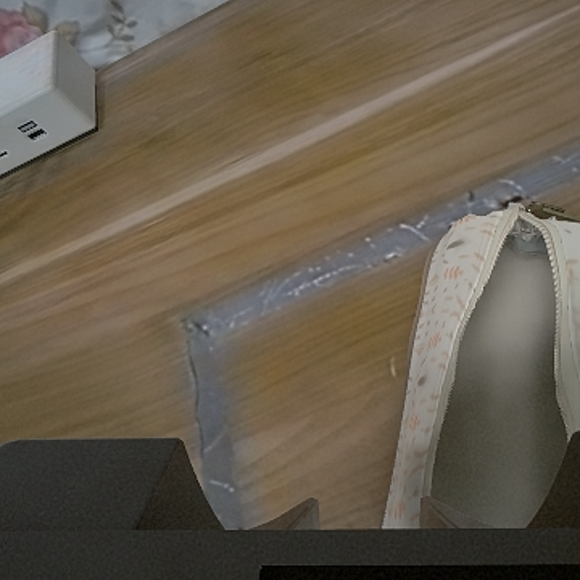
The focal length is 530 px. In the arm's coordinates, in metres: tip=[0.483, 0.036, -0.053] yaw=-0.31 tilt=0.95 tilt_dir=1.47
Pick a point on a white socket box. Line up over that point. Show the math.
White socket box: at (55, 99)
Going straight down, the gripper lands at: (403, 514)
Offset right in the image ≈ -0.237 m
Offset up in the image ≈ 0.277 m
Image right, in the arm's axes = (cos(yaw), sin(yaw)) = (cos(-0.31), sin(-0.31)) = (0.952, -0.305)
Image up, in the arm's axes = (-sin(yaw), cos(yaw)) = (0.305, 0.952)
Move = offset right * image right + offset up * image up = -0.237 * (0.952, -0.305) + 0.277 * (0.305, 0.952) = (-0.141, 0.336) m
New position = tip + move = (0.483, 0.036) + (-0.141, 0.336) = (0.342, 0.372) m
Length of the move = sqrt((-0.141)^2 + 0.336^2) = 0.364 m
Lined up before the move (within 0.02 m)? 0.364 >= 0.02, so no
